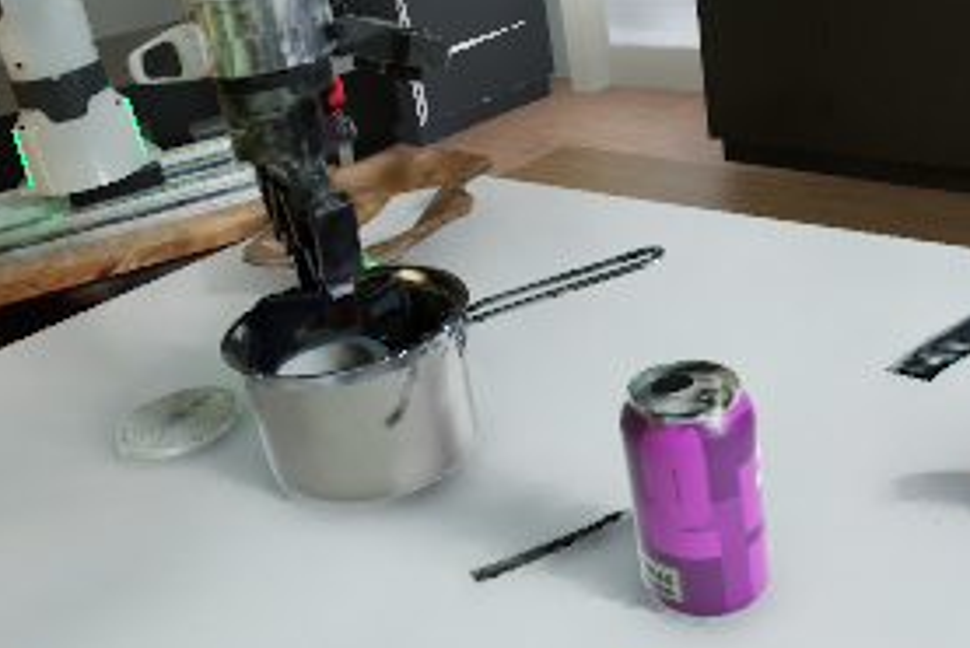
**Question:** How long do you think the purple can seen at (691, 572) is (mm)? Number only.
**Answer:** 130

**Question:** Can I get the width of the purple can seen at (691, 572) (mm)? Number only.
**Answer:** 64

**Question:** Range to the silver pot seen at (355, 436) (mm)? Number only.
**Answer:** 708

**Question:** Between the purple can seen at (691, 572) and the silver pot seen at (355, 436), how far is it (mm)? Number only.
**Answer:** 237

